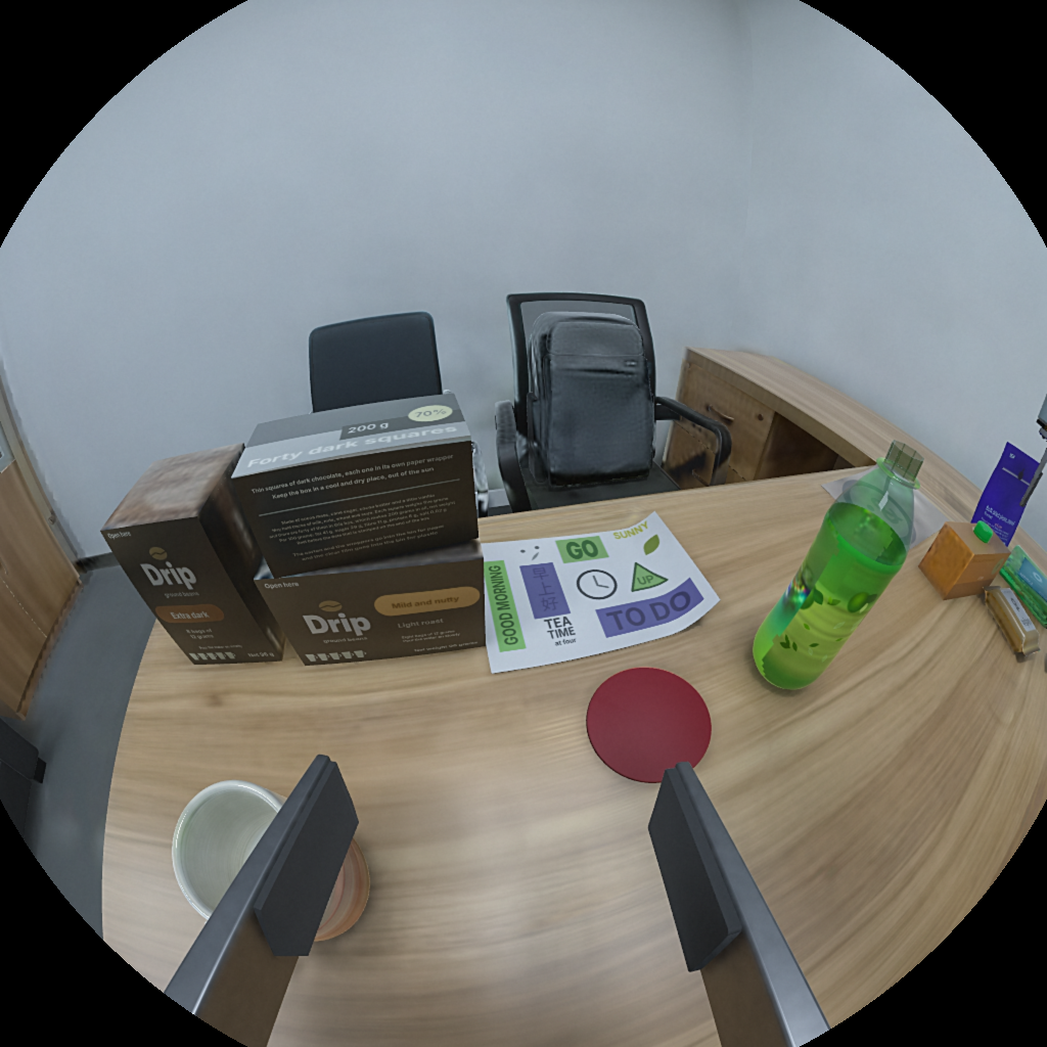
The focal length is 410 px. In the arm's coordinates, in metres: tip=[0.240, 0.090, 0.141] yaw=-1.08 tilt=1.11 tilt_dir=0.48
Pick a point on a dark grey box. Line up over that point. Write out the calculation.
Dark grey box: pixel (310, 508)
Spot straight below the gripper: (506, 853)
Gap right in the picture ≈ -0.104 m
Gap up in the picture ≈ 0.133 m
Picture right, in the arm's axes = (cos(yaw), sin(yaw)) = (cos(-1.08), sin(-1.08)) = (0.471, -0.882)
Picture up, in the arm's axes = (-sin(yaw), cos(yaw)) = (0.882, 0.471)
Move = gap right * picture right + gap up * picture up = -0.104 * (0.471, -0.882) + 0.133 * (0.882, 0.471) = (0.068, 0.154) m
Target = tip + move = (0.240, 0.090) + (0.068, 0.154) = (0.308, 0.244) m
Distance to move = sqrt(0.068^2 + 0.154^2) = 0.168 m
Lined up already (within 0.02 m)? 0.168 >= 0.02, so no
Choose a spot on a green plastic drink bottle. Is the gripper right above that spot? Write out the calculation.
Green plastic drink bottle: pixel (870, 533)
Spot straight below the gripper: (506, 853)
Gap right in the picture ≈ 0.198 m
Gap up in the picture ≈ 0.104 m
Picture right, in the arm's axes = (cos(yaw), sin(yaw)) = (cos(-1.08), sin(-1.08)) = (0.471, -0.882)
Picture up, in the arm's axes = (-sin(yaw), cos(yaw)) = (0.882, 0.471)
Move = gap right * picture right + gap up * picture up = 0.198 * (0.471, -0.882) + 0.104 * (0.882, 0.471) = (0.185, -0.126) m
Target = tip + move = (0.240, 0.090) + (0.185, -0.126) = (0.425, -0.036) m
Distance to move = sqrt(0.185^2 + (-0.126)^2) = 0.224 m
Lined up (within 0.02 m)? 0.224 >= 0.02, so no
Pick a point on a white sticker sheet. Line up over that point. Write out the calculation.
White sticker sheet: pixel (634, 597)
Spot straight below the gripper: (506, 853)
Gap right in the picture ≈ 0.105 m
Gap up in the picture ≈ 0.198 m
Picture right, in the arm's axes = (cos(yaw), sin(yaw)) = (cos(-1.08), sin(-1.08)) = (0.471, -0.882)
Picture up, in the arm's axes = (-sin(yaw), cos(yaw)) = (0.882, 0.471)
Move = gap right * picture right + gap up * picture up = 0.105 * (0.471, -0.882) + 0.198 * (0.882, 0.471) = (0.224, 0.001) m
Target = tip + move = (0.240, 0.090) + (0.224, 0.001) = (0.464, 0.091) m
Distance to move = sqrt(0.224^2 + 0.001^2) = 0.224 m
Lined up already (within 0.02 m)? 0.224 >= 0.02, so no
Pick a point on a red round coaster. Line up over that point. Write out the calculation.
Red round coaster: pixel (622, 734)
Spot straight below the gripper: (506, 853)
Gap right in the picture ≈ 0.074 m
Gap up in the picture ≈ 0.075 m
Picture right, in the arm's axes = (cos(yaw), sin(yaw)) = (cos(-1.08), sin(-1.08)) = (0.471, -0.882)
Picture up, in the arm's axes = (-sin(yaw), cos(yaw)) = (0.882, 0.471)
Move = gap right * picture right + gap up * picture up = 0.074 * (0.471, -0.882) + 0.075 * (0.882, 0.471) = (0.101, -0.030) m
Target = tip + move = (0.240, 0.090) + (0.101, -0.030) = (0.341, 0.060) m
Distance to move = sqrt(0.101^2 + (-0.030)^2) = 0.105 m
Lined up already (within 0.02 m)? 0.105 >= 0.02, so no
